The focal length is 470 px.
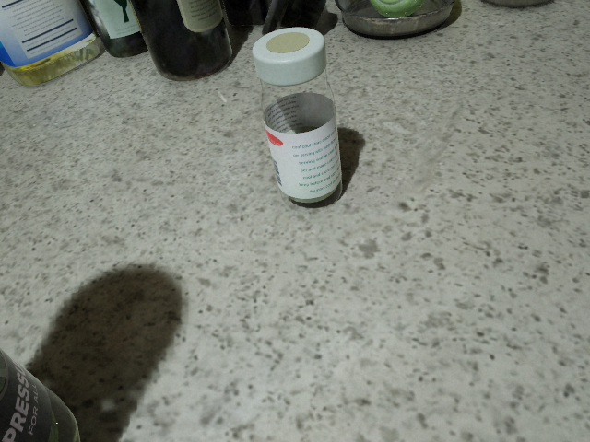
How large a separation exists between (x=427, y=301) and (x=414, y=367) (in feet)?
0.137

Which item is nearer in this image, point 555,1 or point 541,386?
point 541,386

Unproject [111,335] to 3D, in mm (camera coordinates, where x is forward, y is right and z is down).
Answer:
(281, -111, 69)

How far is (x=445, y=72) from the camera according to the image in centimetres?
42.9

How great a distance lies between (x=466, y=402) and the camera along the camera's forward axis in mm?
225

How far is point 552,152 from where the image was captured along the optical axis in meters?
0.336

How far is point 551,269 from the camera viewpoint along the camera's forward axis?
26.9 centimetres

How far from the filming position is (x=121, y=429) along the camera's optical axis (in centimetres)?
24.0

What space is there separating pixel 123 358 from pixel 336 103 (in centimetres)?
27.4

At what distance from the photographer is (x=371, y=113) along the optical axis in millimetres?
400

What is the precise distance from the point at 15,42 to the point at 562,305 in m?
0.547

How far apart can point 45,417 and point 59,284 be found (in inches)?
5.33

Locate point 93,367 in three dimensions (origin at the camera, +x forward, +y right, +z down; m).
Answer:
(0.268, -0.116, 0.084)

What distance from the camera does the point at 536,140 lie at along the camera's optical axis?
1.139 ft

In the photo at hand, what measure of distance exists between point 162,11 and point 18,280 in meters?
0.267

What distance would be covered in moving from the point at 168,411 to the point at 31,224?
0.208 meters

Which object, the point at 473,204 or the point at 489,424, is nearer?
the point at 489,424

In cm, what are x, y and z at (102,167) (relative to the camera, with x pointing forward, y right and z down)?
(40.3, -16.6, -4.7)

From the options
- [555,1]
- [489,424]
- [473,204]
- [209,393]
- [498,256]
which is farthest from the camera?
[555,1]

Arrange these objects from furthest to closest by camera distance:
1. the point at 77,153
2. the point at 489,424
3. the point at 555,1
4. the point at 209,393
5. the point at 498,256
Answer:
the point at 555,1 → the point at 77,153 → the point at 498,256 → the point at 209,393 → the point at 489,424

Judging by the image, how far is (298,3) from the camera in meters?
0.477

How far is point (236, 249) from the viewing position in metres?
0.315

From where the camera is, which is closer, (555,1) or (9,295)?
(9,295)
